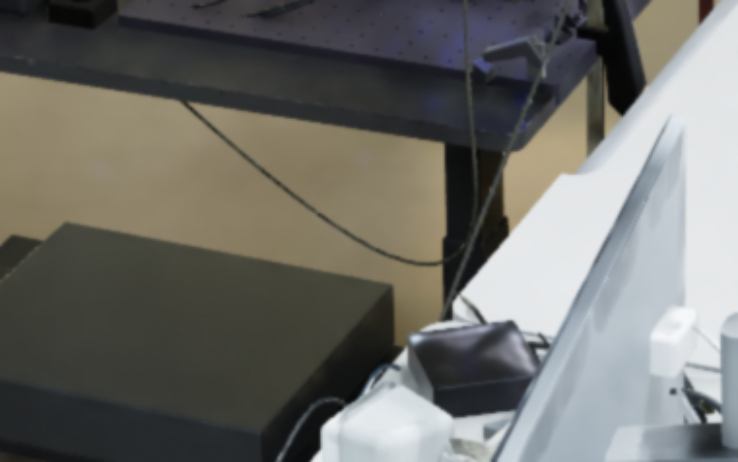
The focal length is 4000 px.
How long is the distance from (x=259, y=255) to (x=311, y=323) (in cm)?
59.4

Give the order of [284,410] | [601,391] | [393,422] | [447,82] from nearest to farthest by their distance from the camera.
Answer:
[601,391], [393,422], [447,82], [284,410]

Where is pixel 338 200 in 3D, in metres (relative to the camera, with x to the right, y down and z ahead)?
(-0.043, -0.043, 5.771)

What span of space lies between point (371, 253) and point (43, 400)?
32.35 inches

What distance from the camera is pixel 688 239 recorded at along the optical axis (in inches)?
162.44

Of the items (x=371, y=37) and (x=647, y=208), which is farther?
(x=371, y=37)

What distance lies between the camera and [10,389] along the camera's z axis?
4950 millimetres

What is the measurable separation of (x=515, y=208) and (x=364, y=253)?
0.250 m

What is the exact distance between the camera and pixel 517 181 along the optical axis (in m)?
5.809

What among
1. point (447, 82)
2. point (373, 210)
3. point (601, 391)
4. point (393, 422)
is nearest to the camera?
point (601, 391)

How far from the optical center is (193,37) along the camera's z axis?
4522mm

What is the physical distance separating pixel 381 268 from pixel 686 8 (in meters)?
0.962

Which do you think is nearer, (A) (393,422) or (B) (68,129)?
(A) (393,422)

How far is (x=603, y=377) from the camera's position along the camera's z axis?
3.120 m

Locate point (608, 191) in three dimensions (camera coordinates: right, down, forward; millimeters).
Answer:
(254, -42, 4226)

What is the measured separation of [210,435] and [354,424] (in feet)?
3.967

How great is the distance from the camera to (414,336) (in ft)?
12.757

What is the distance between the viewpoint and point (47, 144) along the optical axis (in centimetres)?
595.6

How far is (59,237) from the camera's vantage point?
527.1cm

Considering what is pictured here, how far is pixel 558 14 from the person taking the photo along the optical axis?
451.8 cm

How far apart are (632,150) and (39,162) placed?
5.822 feet

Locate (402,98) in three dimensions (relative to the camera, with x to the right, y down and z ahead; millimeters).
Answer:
(37, -145, 4367)

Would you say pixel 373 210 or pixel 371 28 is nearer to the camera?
pixel 371 28
